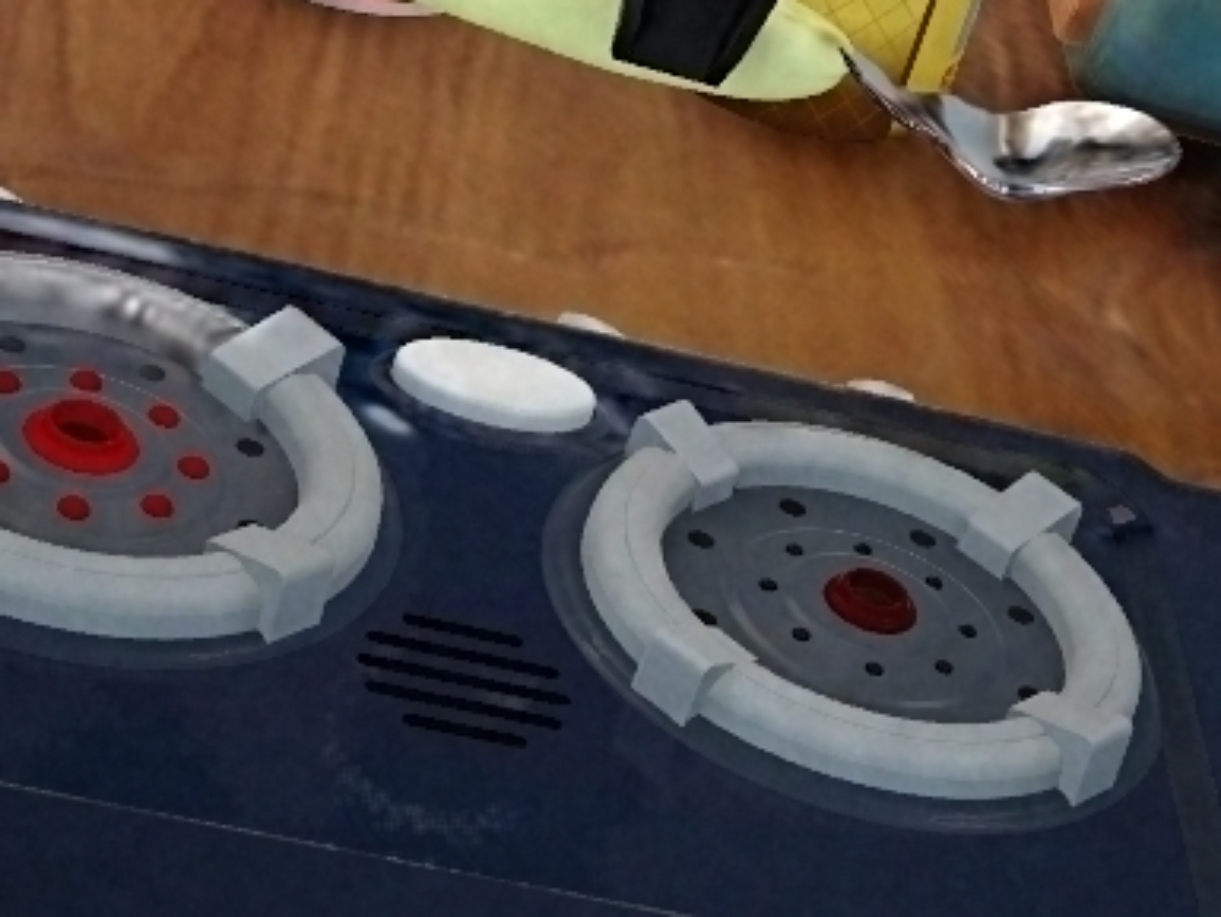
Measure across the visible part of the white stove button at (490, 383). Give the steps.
True span ≈ 3.0 cm
Endpoints: (394, 360), (592, 409)
Span in pixels = √((592 − 394)² + (409 − 360)²) = 204 px
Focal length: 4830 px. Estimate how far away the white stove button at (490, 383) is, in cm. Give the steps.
Distance = focal length × true span / span in pixels = 4830 × 3.0 / 204 = 71.0 cm
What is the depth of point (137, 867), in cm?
57.9
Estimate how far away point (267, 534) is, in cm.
63.6
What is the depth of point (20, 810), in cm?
58.1
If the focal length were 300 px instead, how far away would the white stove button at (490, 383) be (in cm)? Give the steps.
Distance = focal length × true span / span in pixels = 300 × 3.0 / 204 = 4.4 cm
